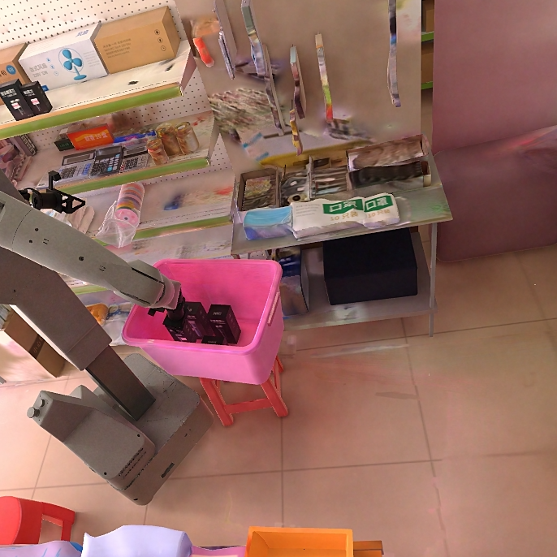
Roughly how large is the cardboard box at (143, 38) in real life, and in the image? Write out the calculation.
Actual span ~ 28.5 cm
Endpoints: (100, 51), (176, 29)
Span in the image = sqrt((176 - 100)**2 + (51 - 29)**2) = 79 px
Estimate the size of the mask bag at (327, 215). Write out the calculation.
Actual span ~ 25.8 cm
Endpoints: (293, 220), (364, 210)
Span in the image = sqrt((364 - 293)**2 + (220 - 210)**2) = 72 px
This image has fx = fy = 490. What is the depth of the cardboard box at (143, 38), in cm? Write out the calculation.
Distance from the camera = focal length * actual span / span in the image = 490 * 28.5 / 79 = 176.8 cm
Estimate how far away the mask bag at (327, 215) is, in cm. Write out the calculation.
Distance from the camera = focal length * actual span / span in the image = 490 * 25.8 / 72 = 175.6 cm
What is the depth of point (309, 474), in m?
2.028
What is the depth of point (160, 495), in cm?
214.3
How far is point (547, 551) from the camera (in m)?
1.655
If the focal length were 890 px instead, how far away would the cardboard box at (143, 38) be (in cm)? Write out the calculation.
Distance from the camera = focal length * actual span / span in the image = 890 * 28.5 / 79 = 321.1 cm
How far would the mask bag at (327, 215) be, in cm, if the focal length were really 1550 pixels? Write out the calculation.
Distance from the camera = focal length * actual span / span in the image = 1550 * 25.8 / 72 = 555.4 cm
